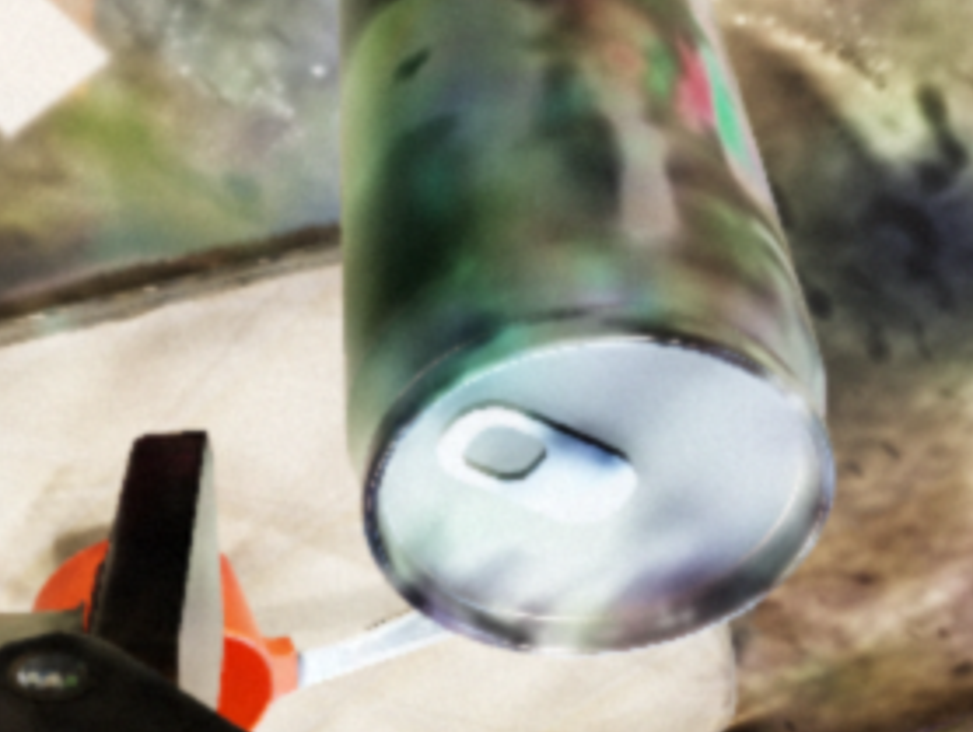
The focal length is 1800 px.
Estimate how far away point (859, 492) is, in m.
0.431
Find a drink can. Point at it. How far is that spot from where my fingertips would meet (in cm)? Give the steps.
Where the fingertips would meet: at (666, 449), depth: about 17.4 cm
Drink can: at (519, 453), depth: about 20.5 cm
Forward = object depth - fingertip depth = 20.5 - 17.4 = 3.1 cm
Right of the fingertips: about -1.1 cm
Down from the fingertips: about 0.2 cm
Total distance = sqrt(forward^2 + right^2 + down^2) = sqrt(3.1^2 + (-1.1)^2 + 0.2^2) = 3.3 cm
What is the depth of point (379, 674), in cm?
46.3
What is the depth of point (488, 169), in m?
0.209
